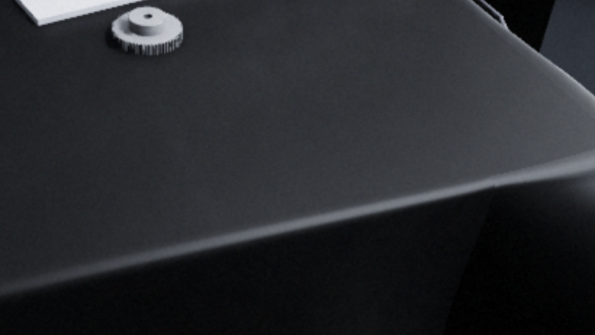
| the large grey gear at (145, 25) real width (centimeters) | 6.1 |
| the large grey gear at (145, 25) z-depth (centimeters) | 74.1 |
